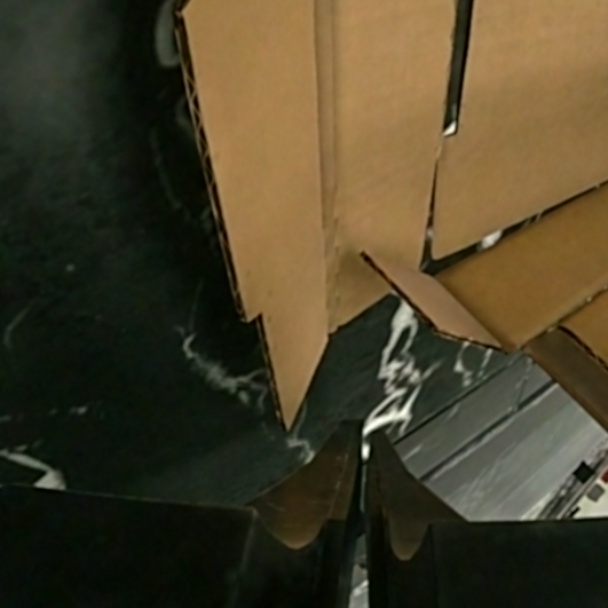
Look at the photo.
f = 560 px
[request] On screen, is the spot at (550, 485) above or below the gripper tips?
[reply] Below.
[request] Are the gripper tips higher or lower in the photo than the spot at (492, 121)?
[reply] Lower.
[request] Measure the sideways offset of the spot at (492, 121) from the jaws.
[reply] 27 mm to the right.
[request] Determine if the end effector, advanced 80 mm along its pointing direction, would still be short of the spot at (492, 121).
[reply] No.
